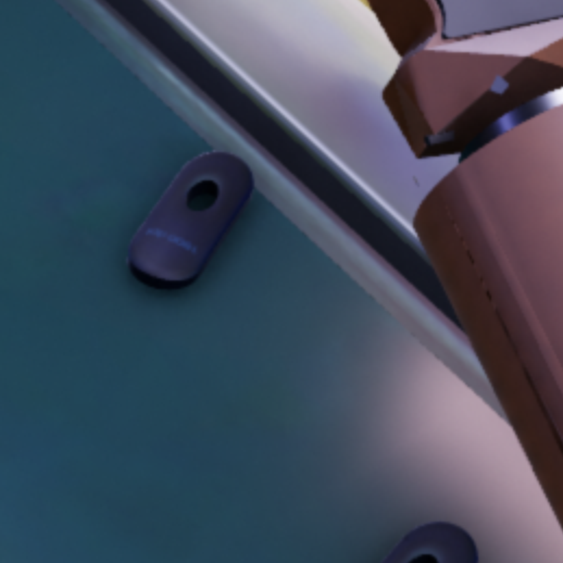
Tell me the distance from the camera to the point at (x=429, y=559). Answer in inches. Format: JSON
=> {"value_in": 43.2}
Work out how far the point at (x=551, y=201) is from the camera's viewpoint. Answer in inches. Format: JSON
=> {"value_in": 28.0}
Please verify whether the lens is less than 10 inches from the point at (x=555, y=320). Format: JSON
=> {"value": false}
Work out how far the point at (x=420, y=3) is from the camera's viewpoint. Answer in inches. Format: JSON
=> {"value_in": 29.2}
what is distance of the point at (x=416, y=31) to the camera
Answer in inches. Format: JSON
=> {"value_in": 29.4}
